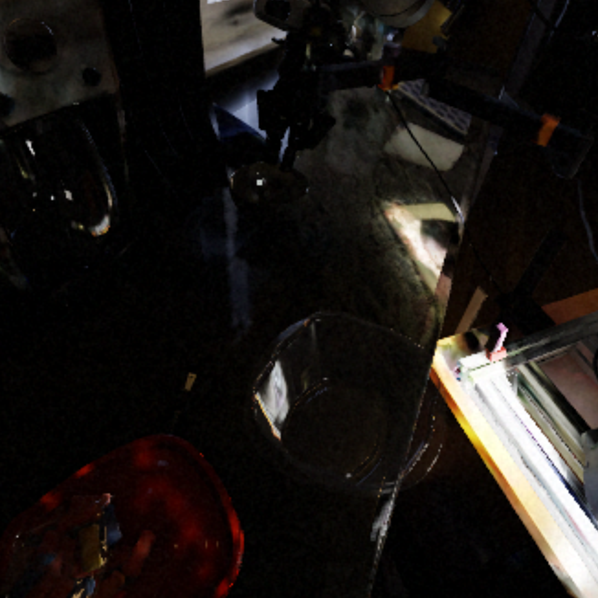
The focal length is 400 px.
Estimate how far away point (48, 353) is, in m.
0.437
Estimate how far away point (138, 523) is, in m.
0.328
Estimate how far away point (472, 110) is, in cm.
46.4
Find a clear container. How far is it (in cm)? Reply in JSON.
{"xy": [358, 417], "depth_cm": 43.0}
